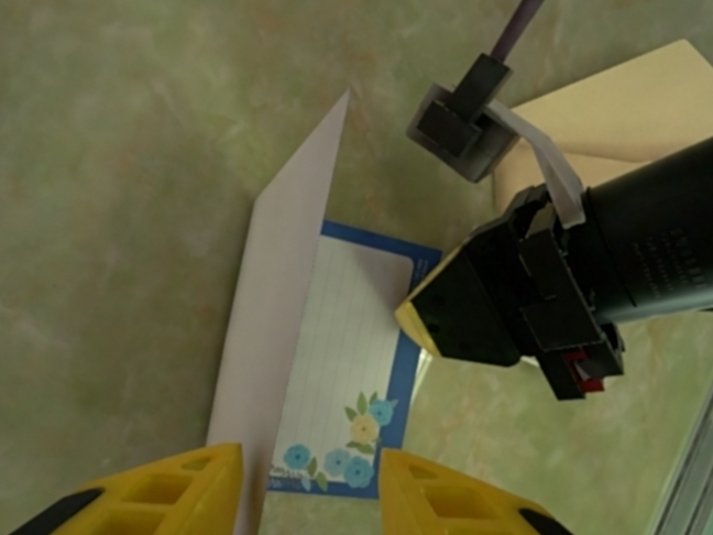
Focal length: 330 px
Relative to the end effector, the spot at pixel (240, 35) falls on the left.
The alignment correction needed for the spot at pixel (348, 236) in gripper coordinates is 1.7 centimetres to the right and 4.2 centimetres up.
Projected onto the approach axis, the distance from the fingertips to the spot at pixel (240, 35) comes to 15.8 centimetres.
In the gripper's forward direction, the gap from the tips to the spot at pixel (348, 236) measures 13.5 centimetres.
